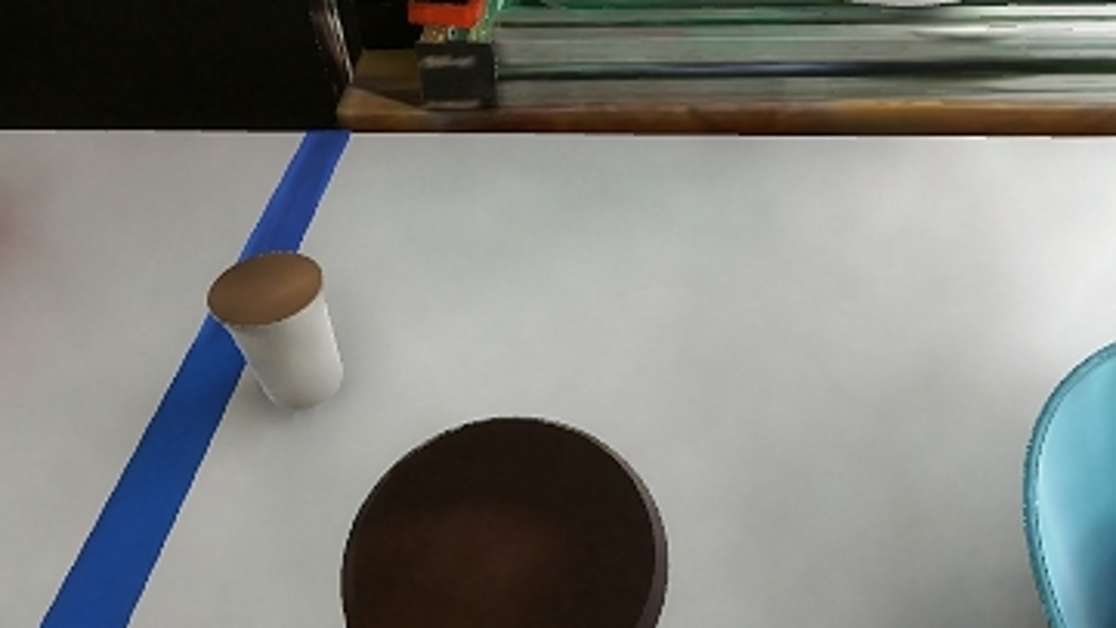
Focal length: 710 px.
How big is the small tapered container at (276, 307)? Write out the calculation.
Actual size ≈ 5.4 cm
Opposite edges: (244, 260), (336, 392)
Size in pixels = sqrt((336 - 244)^2 + (392 - 260)^2) = 161 px
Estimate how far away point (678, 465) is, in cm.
22.7
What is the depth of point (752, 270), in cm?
29.4
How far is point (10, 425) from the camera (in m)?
0.238
